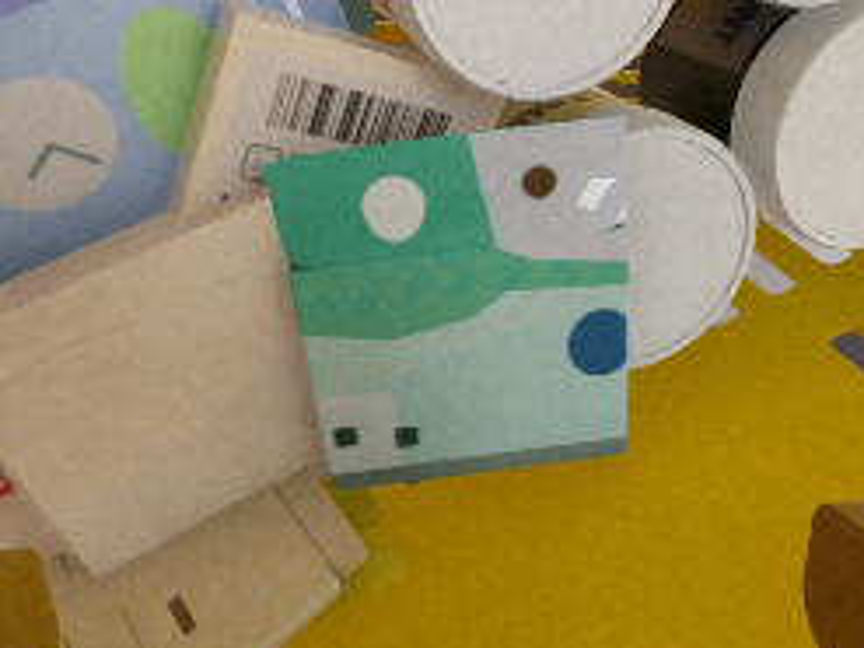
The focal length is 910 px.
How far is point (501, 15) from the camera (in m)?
0.16
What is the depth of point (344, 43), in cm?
16.3
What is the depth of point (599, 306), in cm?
17.0
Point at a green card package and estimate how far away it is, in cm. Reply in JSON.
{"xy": [466, 309], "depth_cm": 16.8}
